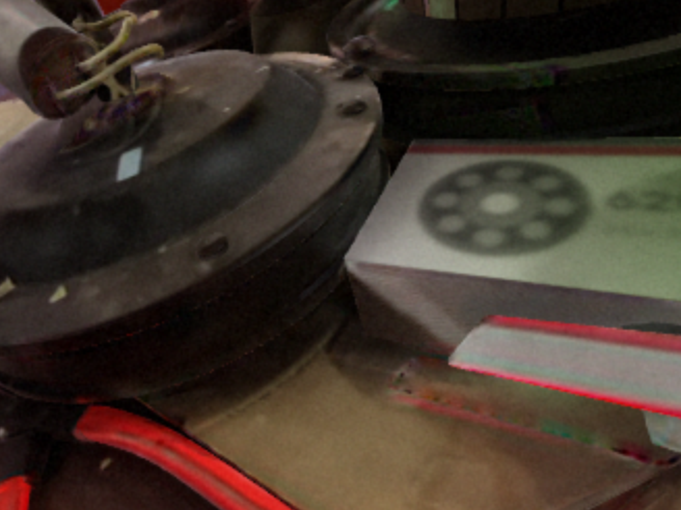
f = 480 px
> how far the red handled pliers seen at (7,426) from the dark brown fan motor seen at (160,175)
108 mm
> How far away does the dark brown fan motor seen at (160,175) sit from the point where this was shot?
133 mm
> Tell me if the point at (21,168) is beyond 200 mm from the camera.
nope
